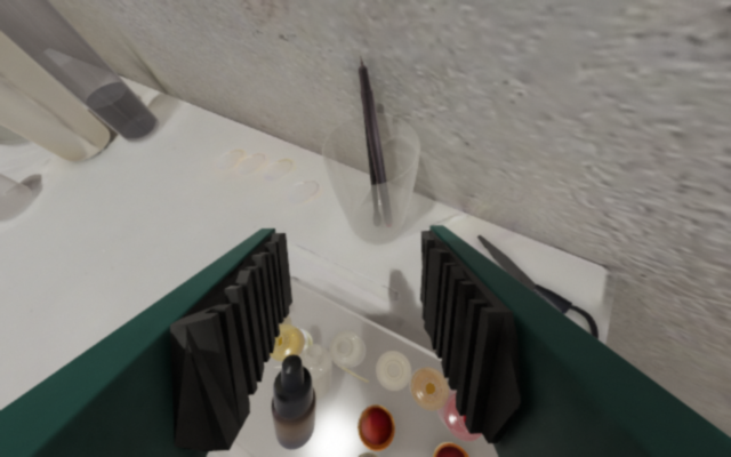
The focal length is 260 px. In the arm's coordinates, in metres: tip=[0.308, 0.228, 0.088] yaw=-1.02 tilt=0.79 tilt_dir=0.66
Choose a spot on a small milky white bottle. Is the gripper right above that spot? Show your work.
Small milky white bottle: at (393, 374)
Where the gripper would land: (379, 331)
Offset right in the image ≈ 0.010 m
Offset up in the image ≈ -0.032 m
Image right, in the arm's axes = (cos(yaw), sin(yaw)) = (cos(-1.02), sin(-1.02)) = (0.523, -0.852)
Image up, in the arm's axes = (-sin(yaw), cos(yaw)) = (0.852, 0.523)
Move = offset right × image right + offset up × image up = 0.010 × (0.523, -0.852) + (-0.032) × (0.852, 0.523) = (-0.022, -0.025) m
Target = tip + move = (0.308, 0.228) + (-0.022, -0.025) = (0.286, 0.203) m
Distance to move = √((-0.022)² + (-0.025)²) = 0.033 m
Lined up (within 0.02 m)? 0.033 ≥ 0.02, so no
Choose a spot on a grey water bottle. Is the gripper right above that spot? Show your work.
Grey water bottle: at (62, 46)
Where the gripper would land: (379, 331)
Offset right in the image ≈ -0.316 m
Offset up in the image ≈ 0.283 m
Image right, in the arm's axes = (cos(yaw), sin(yaw)) = (cos(-1.02), sin(-1.02)) = (0.523, -0.852)
Image up, in the arm's axes = (-sin(yaw), cos(yaw)) = (0.852, 0.523)
Move = offset right × image right + offset up × image up = -0.316 × (0.523, -0.852) + 0.283 × (0.852, 0.523) = (0.076, 0.417) m
Target = tip + move = (0.308, 0.228) + (0.076, 0.417) = (0.384, 0.645) m
Distance to move = √(0.076² + 0.417²) = 0.424 m
Lined up (within 0.02 m)? 0.424 ≥ 0.02, so no
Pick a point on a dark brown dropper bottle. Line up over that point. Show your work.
Dark brown dropper bottle: at (286, 429)
Where the gripper would land: (379, 331)
Offset right in the image ≈ -0.059 m
Offset up in the image ≈ -0.059 m
Image right, in the arm's axes = (cos(yaw), sin(yaw)) = (cos(-1.02), sin(-1.02)) = (0.523, -0.852)
Image up, in the arm's axes = (-sin(yaw), cos(yaw)) = (0.852, 0.523)
Move = offset right × image right + offset up × image up = -0.059 × (0.523, -0.852) + (-0.059) × (0.852, 0.523) = (-0.081, 0.019) m
Target = tip + move = (0.308, 0.228) + (-0.081, 0.019) = (0.227, 0.247) m
Distance to move = √((-0.081)² + 0.019²) = 0.083 m
Lined up before moving (within 0.02 m)? 0.083 ≥ 0.02, so no
